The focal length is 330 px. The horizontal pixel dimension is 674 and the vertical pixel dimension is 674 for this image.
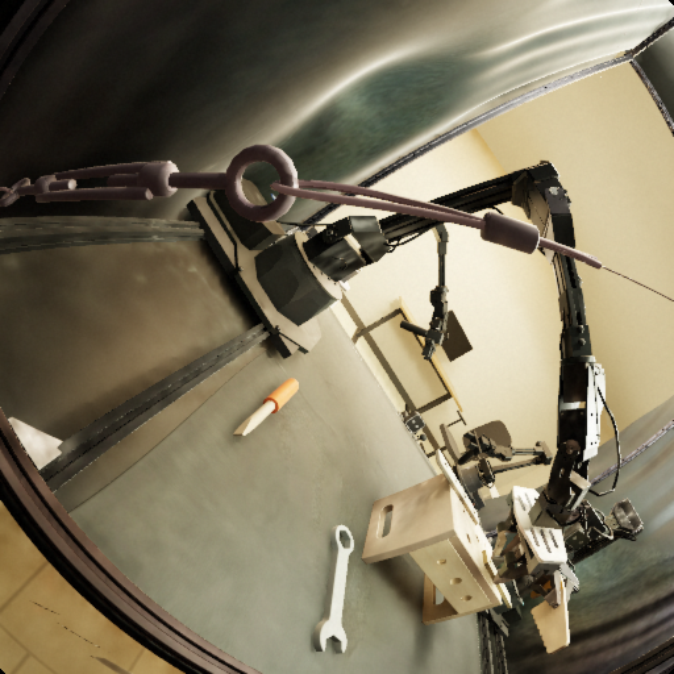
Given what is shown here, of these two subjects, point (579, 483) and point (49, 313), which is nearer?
point (49, 313)

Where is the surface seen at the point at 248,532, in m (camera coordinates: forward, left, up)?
(0.239, 0.076, -0.168)

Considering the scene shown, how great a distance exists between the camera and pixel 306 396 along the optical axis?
468 millimetres

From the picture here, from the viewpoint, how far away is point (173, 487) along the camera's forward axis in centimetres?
20.4

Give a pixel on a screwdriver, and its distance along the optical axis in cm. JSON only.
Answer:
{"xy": [282, 394], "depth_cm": 37.7}

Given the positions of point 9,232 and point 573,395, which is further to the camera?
point 573,395

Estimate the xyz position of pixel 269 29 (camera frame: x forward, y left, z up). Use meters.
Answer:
(0.148, 0.046, 0.209)

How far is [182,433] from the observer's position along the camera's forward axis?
24.2 centimetres

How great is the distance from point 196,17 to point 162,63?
3.7 cm

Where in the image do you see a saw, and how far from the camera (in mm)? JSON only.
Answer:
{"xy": [556, 619], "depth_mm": 272}

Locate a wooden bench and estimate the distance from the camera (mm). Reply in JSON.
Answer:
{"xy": [425, 528], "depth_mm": 339}

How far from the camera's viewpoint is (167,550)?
16.7cm

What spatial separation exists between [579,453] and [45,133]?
533 mm

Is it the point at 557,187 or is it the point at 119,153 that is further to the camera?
the point at 557,187

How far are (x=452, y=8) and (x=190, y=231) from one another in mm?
403

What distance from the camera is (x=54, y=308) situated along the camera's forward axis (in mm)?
180

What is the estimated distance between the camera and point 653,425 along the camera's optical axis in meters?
0.792

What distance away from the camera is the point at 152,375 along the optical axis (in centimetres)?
24.5

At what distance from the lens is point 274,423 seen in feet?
1.201

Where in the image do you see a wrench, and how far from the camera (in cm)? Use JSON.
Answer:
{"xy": [332, 608], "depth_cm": 24.2}

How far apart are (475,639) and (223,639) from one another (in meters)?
0.697
